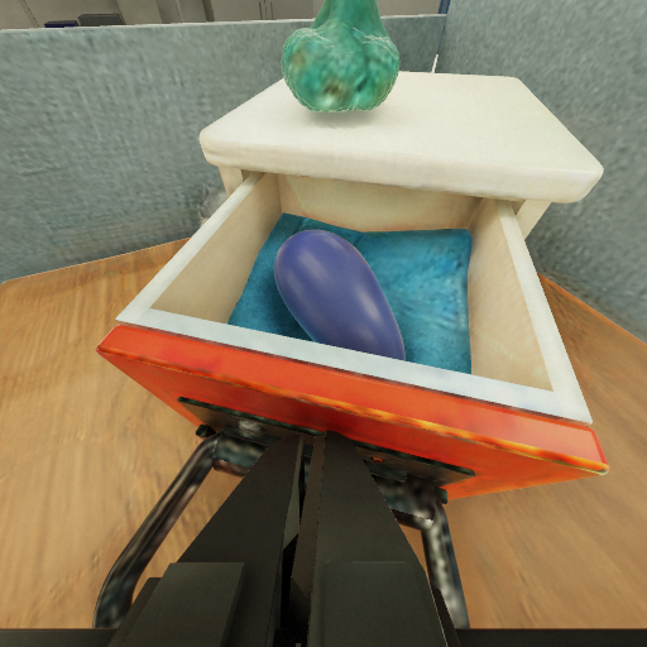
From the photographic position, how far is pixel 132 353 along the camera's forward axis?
63 millimetres

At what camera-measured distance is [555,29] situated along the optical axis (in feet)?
0.538

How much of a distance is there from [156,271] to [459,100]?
0.769 feet

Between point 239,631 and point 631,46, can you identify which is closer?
point 239,631

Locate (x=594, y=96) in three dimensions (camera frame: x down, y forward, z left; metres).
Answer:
(-0.139, 0.159, -0.167)

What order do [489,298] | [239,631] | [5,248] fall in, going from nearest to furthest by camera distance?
[239,631] → [489,298] → [5,248]

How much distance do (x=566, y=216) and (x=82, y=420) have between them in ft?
1.115

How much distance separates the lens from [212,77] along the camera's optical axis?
7.18 inches

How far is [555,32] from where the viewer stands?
0.539ft

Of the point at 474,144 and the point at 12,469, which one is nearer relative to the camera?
the point at 474,144

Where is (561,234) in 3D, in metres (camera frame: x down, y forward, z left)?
(-0.068, 0.198, -0.182)

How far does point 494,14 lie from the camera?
18.9cm

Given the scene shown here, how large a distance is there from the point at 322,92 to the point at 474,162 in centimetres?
6.3

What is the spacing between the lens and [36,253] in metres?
0.215

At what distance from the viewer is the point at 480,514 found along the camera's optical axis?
114mm

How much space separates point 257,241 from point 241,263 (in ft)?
0.057

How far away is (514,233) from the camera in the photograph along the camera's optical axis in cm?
9.4
